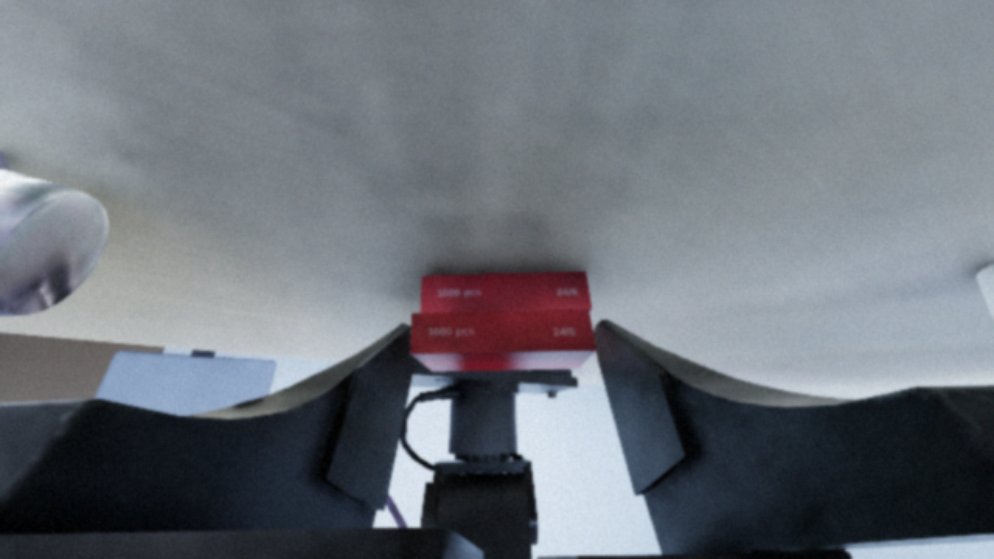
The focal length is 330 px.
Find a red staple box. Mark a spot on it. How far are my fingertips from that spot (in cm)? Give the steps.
Where the fingertips would meet: at (502, 321), depth ≈ 14.4 cm
Red staple box: at (455, 337), depth ≈ 12.8 cm
Ahead = object depth - fingertip depth = 12.8 - 14.4 = -1.6 cm
Right of the fingertips ≈ -1.8 cm
Down from the fingertips ≈ 0.5 cm
Total distance = √(ahead² + right² + down²) = √((-1.6)² + (-1.8)² + 0.5²) = 2.5 cm
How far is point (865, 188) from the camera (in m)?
0.095
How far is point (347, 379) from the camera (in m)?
0.093
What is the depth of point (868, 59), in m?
0.062
